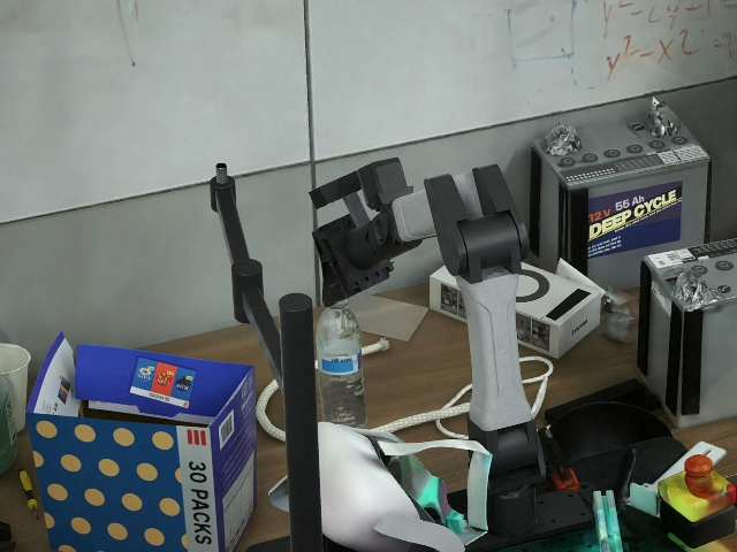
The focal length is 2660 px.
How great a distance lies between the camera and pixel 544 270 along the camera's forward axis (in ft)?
12.885

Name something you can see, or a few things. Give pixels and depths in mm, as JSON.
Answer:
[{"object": "thick white rope", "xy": [425, 416], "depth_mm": 3690}, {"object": "water bottle", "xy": [335, 330], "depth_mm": 3590}, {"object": "crumpled silver wrap", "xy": [565, 138], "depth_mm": 3909}]

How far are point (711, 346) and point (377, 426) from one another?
0.477 meters

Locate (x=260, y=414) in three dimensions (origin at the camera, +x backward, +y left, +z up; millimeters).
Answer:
(-3715, 150, -194)

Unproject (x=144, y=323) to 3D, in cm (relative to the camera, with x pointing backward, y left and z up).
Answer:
(-391.5, 33.0, -7.0)

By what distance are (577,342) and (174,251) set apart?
60.1 cm

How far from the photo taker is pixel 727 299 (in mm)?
3584

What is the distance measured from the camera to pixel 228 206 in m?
2.829

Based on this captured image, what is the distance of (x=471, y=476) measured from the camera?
3.208 metres

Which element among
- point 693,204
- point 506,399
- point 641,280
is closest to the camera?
point 506,399

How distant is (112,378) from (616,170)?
2.807 feet

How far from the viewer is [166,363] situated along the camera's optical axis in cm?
346.3

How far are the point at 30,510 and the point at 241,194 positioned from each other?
587 millimetres

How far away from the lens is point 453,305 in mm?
3918

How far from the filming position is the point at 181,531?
341.3 centimetres

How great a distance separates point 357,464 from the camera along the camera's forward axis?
10.031 ft

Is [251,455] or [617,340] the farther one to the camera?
[617,340]

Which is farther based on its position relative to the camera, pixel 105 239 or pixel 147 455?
pixel 105 239
